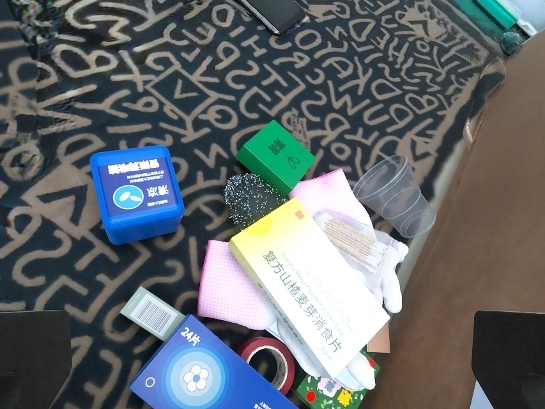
Input: Estimate the camera's range to the blue plastic container near 122,197.
A: 1169 mm
B: 671 mm
C: 385 mm
D: 221 mm
Output: D: 221 mm
Input: Looking at this photo, what's the depth of the yellow white medicine carton near 303,296?
A: 782 mm
B: 239 mm
C: 132 mm
D: 432 mm
Output: B: 239 mm
Input: Checking: how far is the green small carton near 278,150 from my camera right now?
A: 114 mm
B: 188 mm
C: 309 mm
D: 69 mm
Output: C: 309 mm
